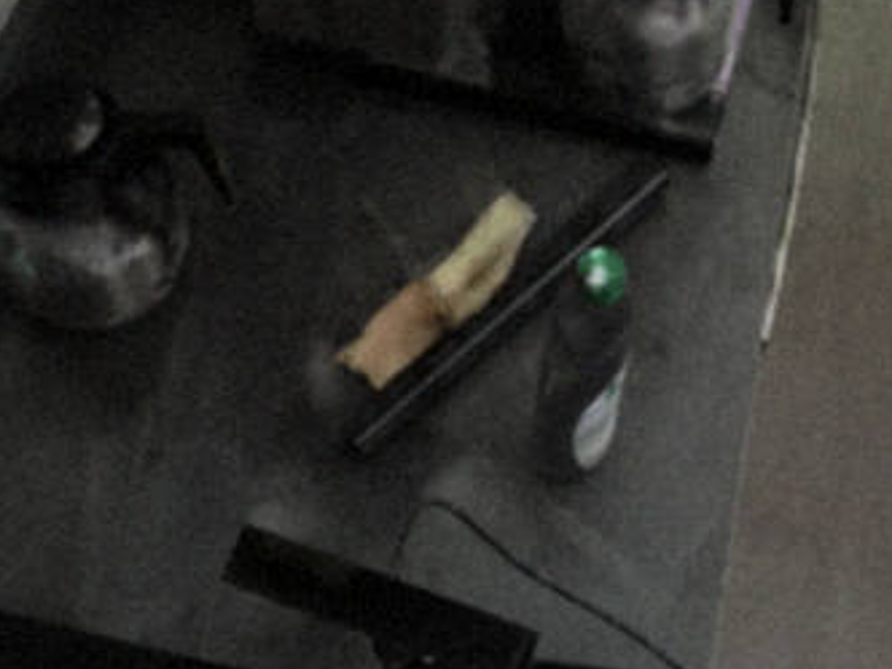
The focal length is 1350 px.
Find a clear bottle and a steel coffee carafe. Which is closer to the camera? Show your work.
Clear bottle: pixel (589, 382), depth ≈ 89.0 cm
Steel coffee carafe: pixel (108, 202), depth ≈ 100.1 cm
Comparison: 89.0 < 100.1
Closer: clear bottle
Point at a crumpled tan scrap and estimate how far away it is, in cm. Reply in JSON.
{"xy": [460, 286], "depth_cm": 109.5}
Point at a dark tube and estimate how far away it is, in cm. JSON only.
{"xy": [611, 227], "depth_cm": 111.6}
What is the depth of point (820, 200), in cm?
231.4
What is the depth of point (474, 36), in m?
1.199
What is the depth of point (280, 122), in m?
1.201
